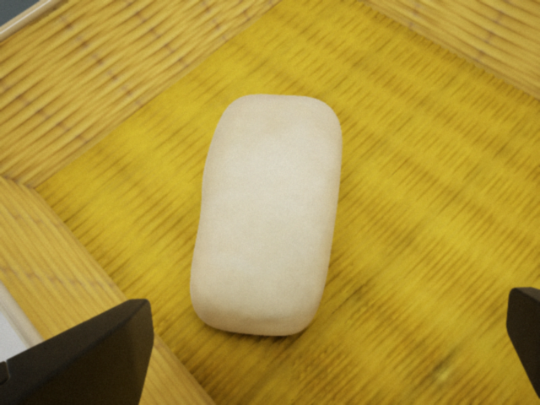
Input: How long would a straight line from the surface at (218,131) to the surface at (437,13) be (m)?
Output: My estimate is 0.147m.
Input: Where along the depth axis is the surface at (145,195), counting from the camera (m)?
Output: It's about 0.264m away.
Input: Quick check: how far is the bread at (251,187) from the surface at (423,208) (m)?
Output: About 0.087m.
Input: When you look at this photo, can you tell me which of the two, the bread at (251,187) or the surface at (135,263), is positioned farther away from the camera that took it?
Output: The surface at (135,263) is more distant.
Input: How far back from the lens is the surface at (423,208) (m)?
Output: Estimated at 0.240m.
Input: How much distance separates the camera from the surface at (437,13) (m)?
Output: 0.284m from the camera.
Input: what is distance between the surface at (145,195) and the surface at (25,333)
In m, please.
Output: I get 0.109m.
